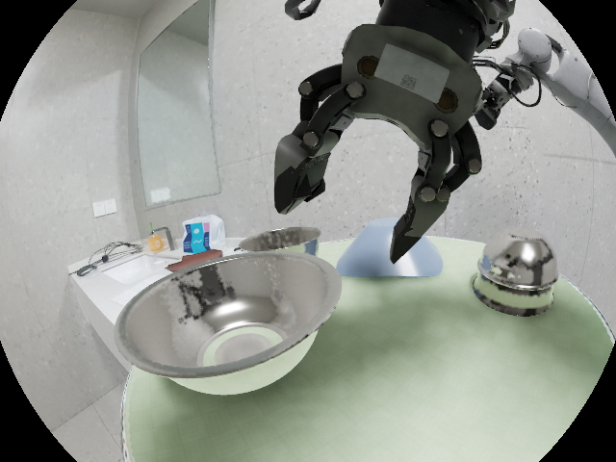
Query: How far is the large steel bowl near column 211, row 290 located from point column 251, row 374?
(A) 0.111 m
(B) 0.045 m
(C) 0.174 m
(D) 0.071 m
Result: (C) 0.174 m
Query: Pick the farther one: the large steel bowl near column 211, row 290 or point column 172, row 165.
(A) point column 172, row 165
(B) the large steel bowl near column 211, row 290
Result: (A) point column 172, row 165
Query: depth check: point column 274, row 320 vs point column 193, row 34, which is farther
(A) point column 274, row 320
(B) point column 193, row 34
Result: (B) point column 193, row 34
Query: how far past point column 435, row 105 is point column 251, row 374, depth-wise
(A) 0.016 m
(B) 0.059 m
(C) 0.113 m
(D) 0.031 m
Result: (D) 0.031 m
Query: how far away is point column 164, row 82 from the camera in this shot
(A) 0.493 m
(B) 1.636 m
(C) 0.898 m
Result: (C) 0.898 m
